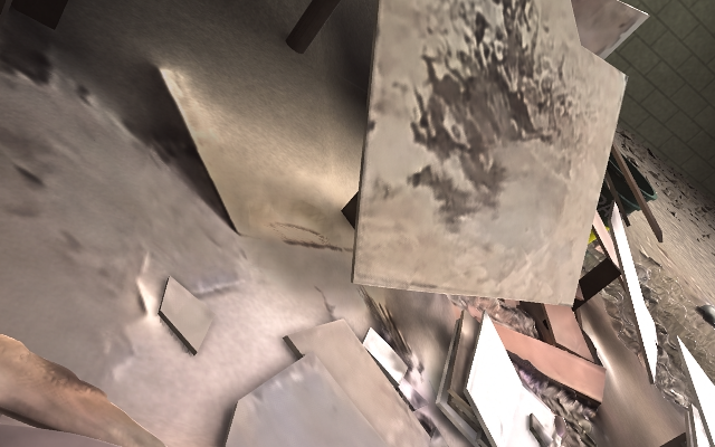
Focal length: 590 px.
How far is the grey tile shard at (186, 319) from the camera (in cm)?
71.4
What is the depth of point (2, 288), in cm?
60.2
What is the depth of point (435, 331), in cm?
104.3
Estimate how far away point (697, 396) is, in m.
1.13
